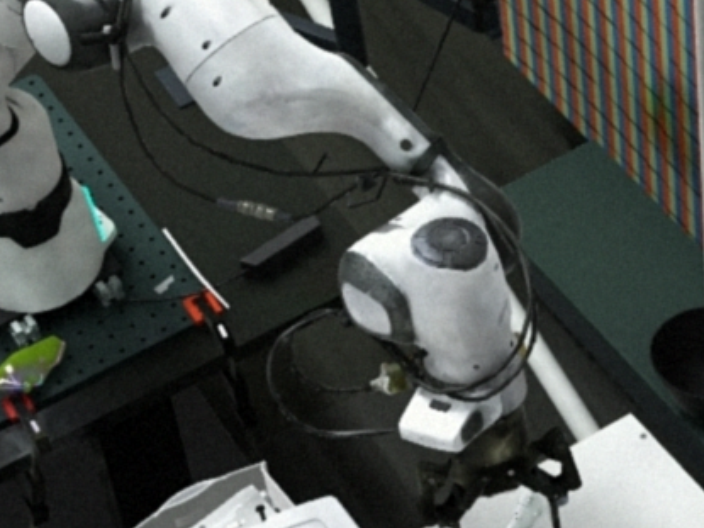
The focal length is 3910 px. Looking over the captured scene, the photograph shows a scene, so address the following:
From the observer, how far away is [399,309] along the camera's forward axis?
3530 mm

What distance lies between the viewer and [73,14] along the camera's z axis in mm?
3632

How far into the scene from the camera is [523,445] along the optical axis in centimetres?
360.2

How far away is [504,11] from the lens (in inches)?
205.56

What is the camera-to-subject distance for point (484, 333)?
11.497 ft

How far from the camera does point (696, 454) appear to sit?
4876mm

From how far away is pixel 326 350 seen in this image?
203.46 inches

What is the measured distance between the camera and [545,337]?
16.839 ft

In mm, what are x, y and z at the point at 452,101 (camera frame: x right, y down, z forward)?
(139, -226, 5458)

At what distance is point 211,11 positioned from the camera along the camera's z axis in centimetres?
358.5
